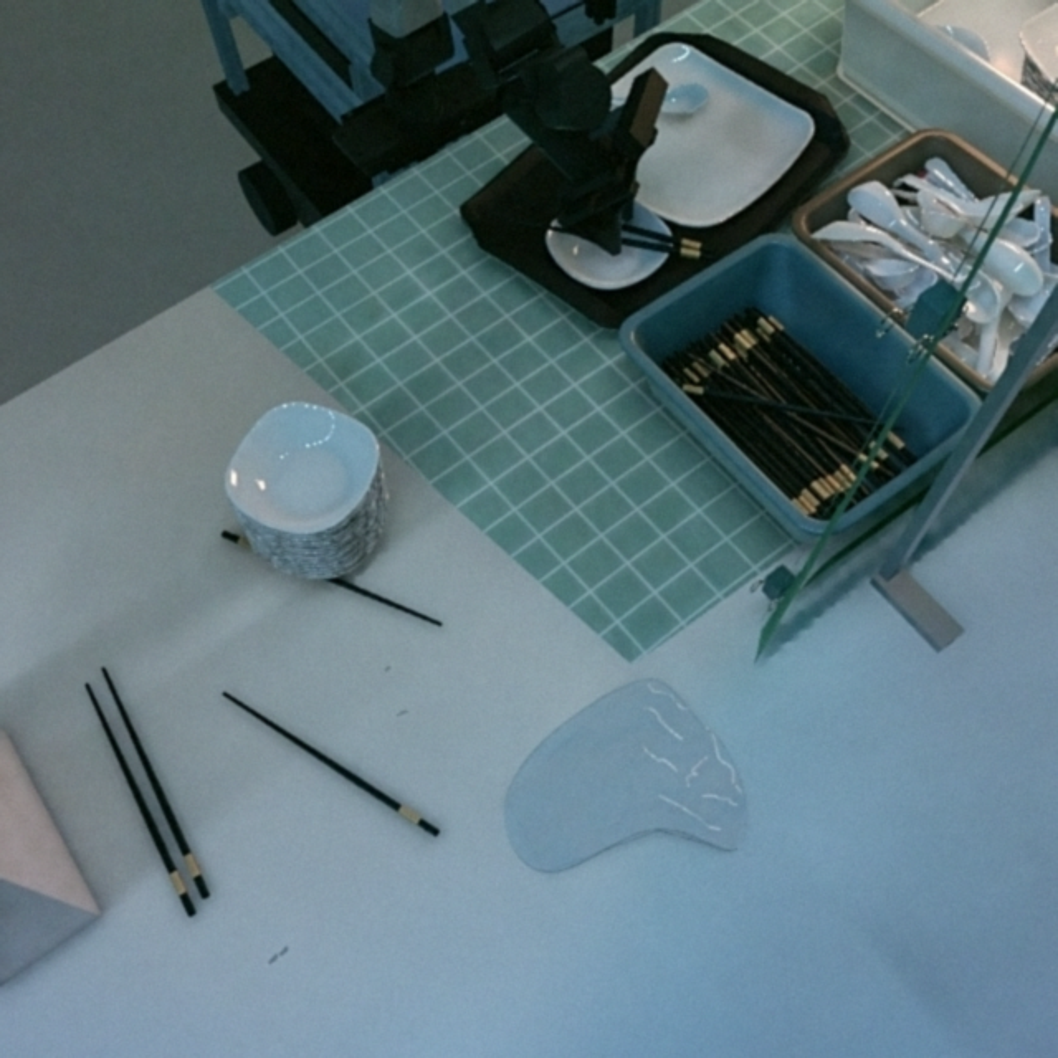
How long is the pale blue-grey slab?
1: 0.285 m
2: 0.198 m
2
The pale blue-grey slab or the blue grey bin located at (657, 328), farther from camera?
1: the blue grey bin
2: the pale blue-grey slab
1
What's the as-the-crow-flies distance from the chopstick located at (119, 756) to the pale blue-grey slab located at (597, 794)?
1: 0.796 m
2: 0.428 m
2
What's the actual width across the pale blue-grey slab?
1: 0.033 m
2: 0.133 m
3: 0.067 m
2
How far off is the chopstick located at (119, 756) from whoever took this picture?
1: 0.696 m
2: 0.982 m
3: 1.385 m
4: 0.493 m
2
